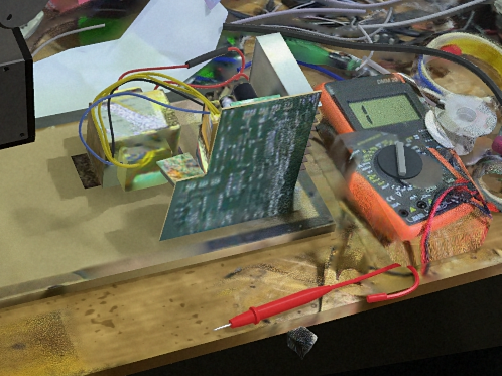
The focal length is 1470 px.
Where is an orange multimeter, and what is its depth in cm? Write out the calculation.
Pixel: (401, 150)
Opposite edges: (351, 192), (447, 137)
Size in the image = √((447 - 351)² + (192 - 137)²) = 111 px
Physical size ≈ 9.8 cm
Depth = focal length × physical size / size in the image = 1470 × 9.8 / 111 = 129.8 cm
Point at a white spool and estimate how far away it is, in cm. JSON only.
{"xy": [464, 118], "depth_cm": 128.4}
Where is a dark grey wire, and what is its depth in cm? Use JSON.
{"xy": [260, 30], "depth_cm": 134.1}
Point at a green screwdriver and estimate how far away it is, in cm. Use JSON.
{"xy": [326, 55], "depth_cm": 133.9}
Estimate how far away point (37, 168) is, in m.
1.221
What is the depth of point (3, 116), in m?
1.027
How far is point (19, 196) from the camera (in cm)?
120.0
